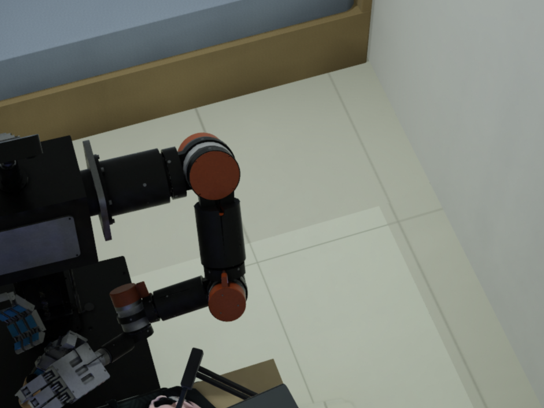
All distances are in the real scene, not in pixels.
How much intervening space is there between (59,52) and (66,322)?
97.5 centimetres

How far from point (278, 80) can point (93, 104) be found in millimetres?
680

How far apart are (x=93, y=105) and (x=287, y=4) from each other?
74.2 centimetres

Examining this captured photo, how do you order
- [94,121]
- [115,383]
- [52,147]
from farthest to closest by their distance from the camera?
[94,121], [115,383], [52,147]

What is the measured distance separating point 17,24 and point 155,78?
506mm

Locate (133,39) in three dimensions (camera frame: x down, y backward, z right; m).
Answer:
(-0.541, -4.613, -0.453)

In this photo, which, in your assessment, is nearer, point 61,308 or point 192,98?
point 61,308

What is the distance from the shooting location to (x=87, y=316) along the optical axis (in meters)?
4.07

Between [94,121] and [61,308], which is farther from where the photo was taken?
[94,121]

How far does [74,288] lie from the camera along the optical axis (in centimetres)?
406.2

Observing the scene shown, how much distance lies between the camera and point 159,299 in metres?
3.39

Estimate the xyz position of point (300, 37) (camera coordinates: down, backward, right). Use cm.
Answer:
(-57.6, -486.2, 9.8)

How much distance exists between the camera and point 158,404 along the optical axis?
351.1cm

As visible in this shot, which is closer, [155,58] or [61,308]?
[61,308]

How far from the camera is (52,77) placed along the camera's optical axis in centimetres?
463.2

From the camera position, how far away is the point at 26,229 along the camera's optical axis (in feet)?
10.41

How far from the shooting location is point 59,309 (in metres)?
4.02

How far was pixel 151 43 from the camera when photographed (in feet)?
15.28

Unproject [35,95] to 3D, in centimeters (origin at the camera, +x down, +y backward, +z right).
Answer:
(-35.8, -465.6, -78.2)

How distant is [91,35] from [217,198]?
57.40 inches

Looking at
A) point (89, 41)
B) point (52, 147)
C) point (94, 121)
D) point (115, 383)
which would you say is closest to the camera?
point (52, 147)

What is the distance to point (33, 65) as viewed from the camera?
179.17 inches

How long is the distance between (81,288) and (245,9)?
3.784 feet
